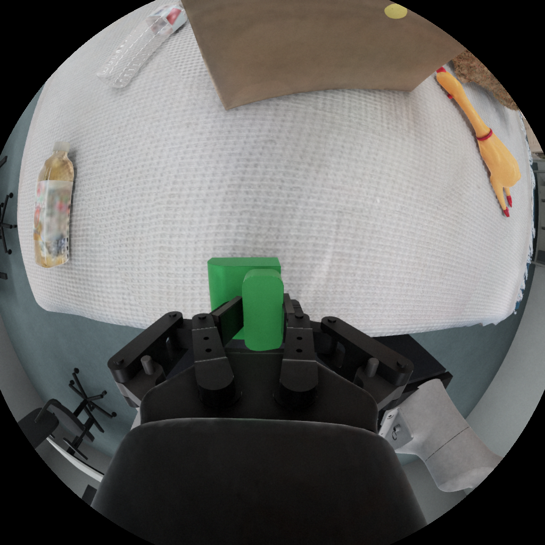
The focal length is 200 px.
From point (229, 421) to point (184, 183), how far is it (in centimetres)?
24.0

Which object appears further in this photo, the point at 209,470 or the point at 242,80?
the point at 242,80

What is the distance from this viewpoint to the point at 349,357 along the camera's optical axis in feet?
0.292

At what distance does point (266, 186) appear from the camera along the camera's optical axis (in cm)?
21.2

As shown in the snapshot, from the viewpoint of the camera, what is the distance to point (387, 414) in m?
0.298

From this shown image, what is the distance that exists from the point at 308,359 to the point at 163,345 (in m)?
0.072

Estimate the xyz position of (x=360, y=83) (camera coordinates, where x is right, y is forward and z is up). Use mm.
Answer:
(111, 161, 238)

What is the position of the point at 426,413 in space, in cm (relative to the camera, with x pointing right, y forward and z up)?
(28.8, 23.8, -26.4)

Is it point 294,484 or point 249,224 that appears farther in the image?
point 249,224

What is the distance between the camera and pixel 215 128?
19.0 cm

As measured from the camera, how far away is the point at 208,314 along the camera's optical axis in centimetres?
11.3

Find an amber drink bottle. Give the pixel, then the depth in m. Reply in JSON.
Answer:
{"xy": [50, 253], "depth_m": 0.169}

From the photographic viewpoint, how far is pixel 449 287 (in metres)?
0.253

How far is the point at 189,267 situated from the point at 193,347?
17.5 cm

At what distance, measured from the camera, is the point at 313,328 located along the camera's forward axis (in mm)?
111

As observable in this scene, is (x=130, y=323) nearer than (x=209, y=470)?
No

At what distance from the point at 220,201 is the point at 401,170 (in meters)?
0.233

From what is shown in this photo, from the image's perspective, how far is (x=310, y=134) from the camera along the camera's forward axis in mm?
197
